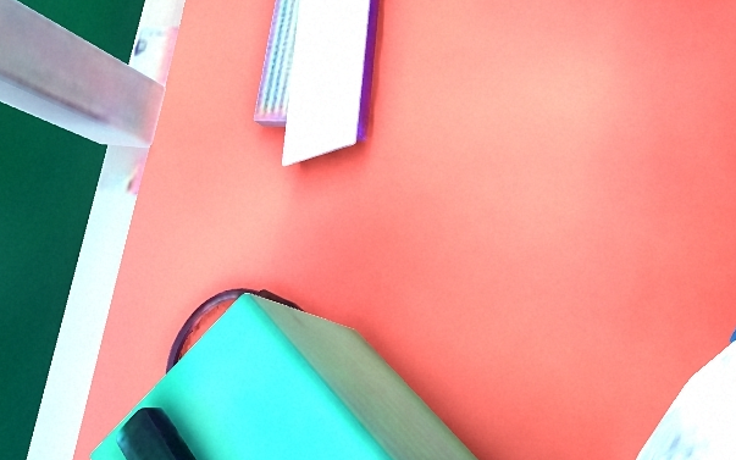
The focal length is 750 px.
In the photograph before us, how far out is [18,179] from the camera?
0.428 meters

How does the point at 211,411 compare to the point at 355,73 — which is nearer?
the point at 211,411

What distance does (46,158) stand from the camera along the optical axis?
0.423m

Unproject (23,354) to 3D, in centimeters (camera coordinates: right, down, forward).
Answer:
(-18.3, 6.6, 39.8)

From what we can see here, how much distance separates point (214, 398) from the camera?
0.233 metres

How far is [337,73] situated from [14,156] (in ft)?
0.746

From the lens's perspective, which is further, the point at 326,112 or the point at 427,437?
the point at 326,112

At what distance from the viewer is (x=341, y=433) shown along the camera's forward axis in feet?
0.702

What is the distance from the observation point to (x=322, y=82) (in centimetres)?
31.9

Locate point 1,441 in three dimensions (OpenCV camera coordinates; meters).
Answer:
(-0.191, 0.110, 0.391)

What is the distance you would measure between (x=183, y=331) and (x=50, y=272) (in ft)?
0.382

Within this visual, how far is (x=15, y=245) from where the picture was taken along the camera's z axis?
0.418m

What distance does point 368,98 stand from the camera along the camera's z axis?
32.1 centimetres

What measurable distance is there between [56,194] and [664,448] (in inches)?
14.54

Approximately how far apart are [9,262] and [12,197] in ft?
0.127

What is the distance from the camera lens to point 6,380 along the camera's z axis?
39.9 centimetres

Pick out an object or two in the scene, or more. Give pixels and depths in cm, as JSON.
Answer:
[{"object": "white flat block", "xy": [335, 25], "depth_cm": 32.3}]

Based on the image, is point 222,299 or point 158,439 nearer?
point 158,439
